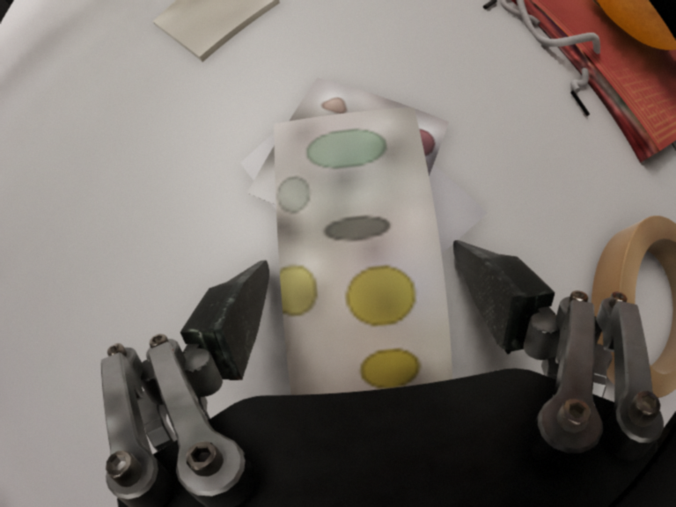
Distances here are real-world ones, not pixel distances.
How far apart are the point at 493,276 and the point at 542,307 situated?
0.061ft

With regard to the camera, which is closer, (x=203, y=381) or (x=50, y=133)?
(x=203, y=381)

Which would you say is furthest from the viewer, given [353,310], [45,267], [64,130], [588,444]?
[64,130]

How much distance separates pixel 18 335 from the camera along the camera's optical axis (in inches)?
5.81

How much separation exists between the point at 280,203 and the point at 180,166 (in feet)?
0.232

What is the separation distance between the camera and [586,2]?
16.3 centimetres

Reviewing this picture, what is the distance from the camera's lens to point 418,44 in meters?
0.169

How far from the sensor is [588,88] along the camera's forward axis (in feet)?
0.516

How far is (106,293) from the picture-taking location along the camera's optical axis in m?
0.148

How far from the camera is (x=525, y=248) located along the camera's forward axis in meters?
0.139

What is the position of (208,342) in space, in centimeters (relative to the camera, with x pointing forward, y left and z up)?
(8.2, 3.7, -2.5)

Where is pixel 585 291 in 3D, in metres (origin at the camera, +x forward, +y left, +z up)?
(0.132, -0.132, -0.020)

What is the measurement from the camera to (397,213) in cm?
13.8

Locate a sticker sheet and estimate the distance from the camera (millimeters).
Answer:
(375, 219), 138 millimeters

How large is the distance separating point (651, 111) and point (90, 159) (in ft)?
1.355

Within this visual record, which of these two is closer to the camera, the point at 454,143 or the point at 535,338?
the point at 535,338

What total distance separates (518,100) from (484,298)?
137 millimetres

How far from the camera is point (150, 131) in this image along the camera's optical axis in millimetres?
168
